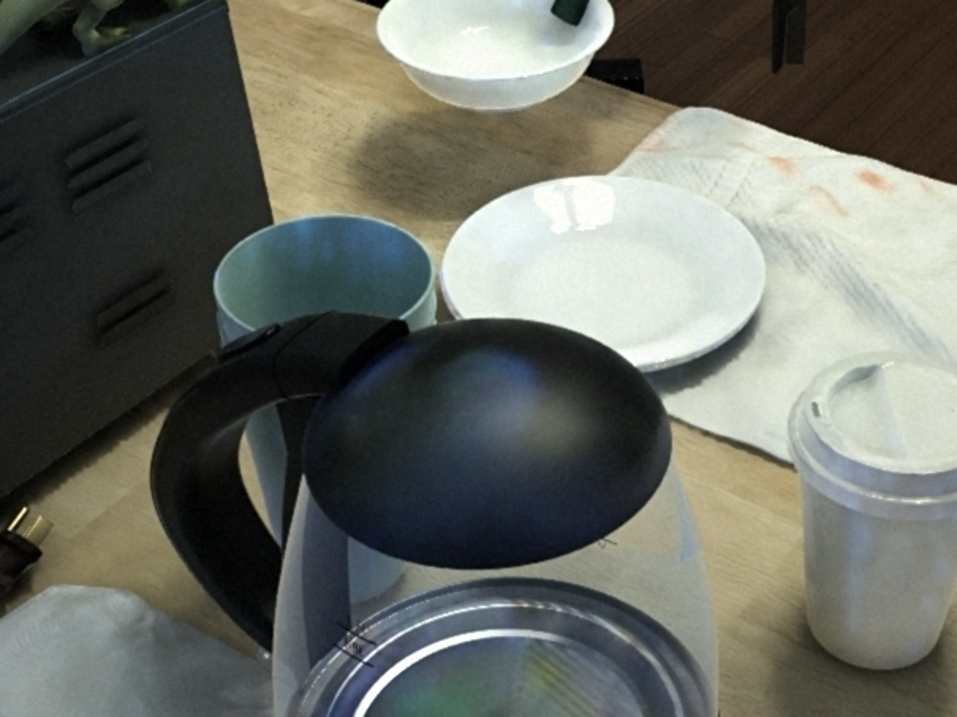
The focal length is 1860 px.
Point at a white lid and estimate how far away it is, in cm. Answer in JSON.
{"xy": [859, 429], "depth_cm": 74.3}
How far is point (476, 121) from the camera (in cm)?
116.9
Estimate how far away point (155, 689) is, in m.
0.77
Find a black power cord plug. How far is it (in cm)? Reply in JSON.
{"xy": [3, 546], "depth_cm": 81.3}
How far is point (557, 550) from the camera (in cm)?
56.9
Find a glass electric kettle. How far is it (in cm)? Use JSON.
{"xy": [589, 586], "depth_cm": 57.9}
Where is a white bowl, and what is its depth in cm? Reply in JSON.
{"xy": [503, 64], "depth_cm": 110.3}
